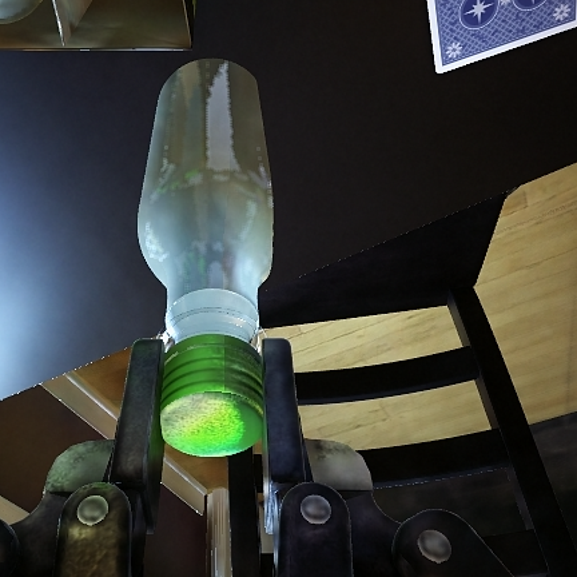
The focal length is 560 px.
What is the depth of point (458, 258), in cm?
84.4
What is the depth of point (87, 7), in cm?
28.7
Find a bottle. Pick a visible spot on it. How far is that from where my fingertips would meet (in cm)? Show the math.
Where the fingertips would meet: pixel (213, 364), depth ~ 13.7 cm
Bottle: pixel (213, 243), depth ~ 15.6 cm
Forward = object depth - fingertip depth = 15.6 - 13.7 = 1.9 cm
Right of the fingertips ~ -0.1 cm
Down from the fingertips ~ -3.1 cm
Distance = sqrt(forward**2 + right**2 + down**2) = sqrt(1.9**2 + (-0.1)**2 + (-3.1)**2) = 3.6 cm
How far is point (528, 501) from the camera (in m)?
0.684
